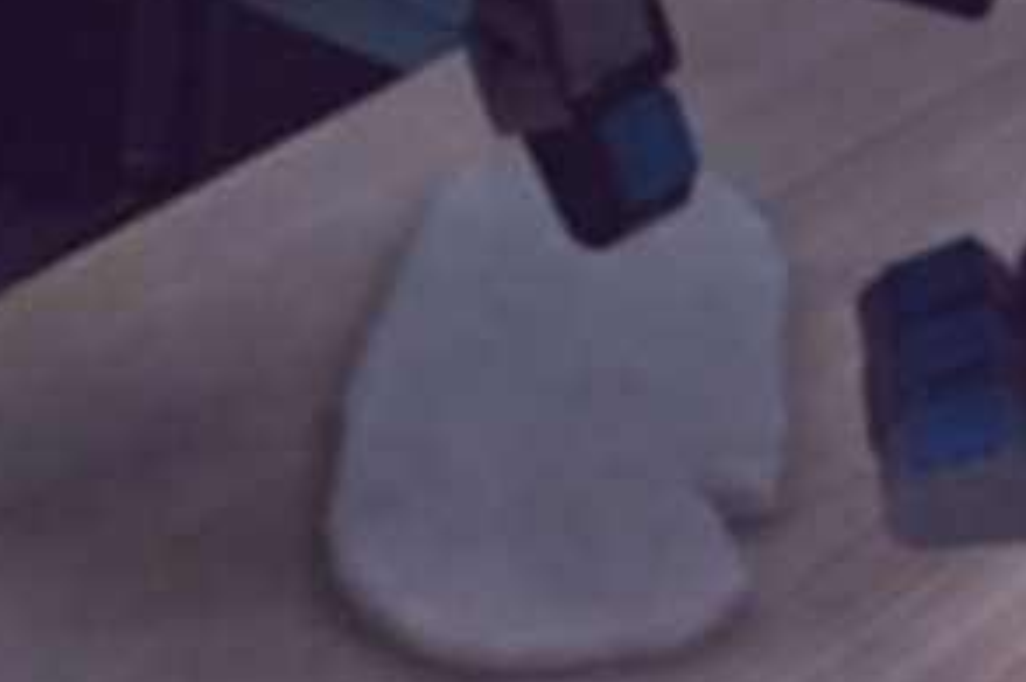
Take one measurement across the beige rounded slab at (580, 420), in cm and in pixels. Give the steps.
True size ≈ 8.8 cm
Edge pixels: (343, 397), (791, 441)
Size in the image = sqrt((791 - 343)^2 + (441 - 397)^2) = 450 px
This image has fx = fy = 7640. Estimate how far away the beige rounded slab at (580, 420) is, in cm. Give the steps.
Distance = focal length * true size / size in the image = 7640 * 8.8 / 450 = 149.4 cm
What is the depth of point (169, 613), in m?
1.437
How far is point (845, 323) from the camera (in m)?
1.539
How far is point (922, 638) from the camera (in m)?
1.446
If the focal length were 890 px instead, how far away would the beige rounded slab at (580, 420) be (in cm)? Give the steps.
Distance = focal length * true size / size in the image = 890 * 8.8 / 450 = 17.4 cm
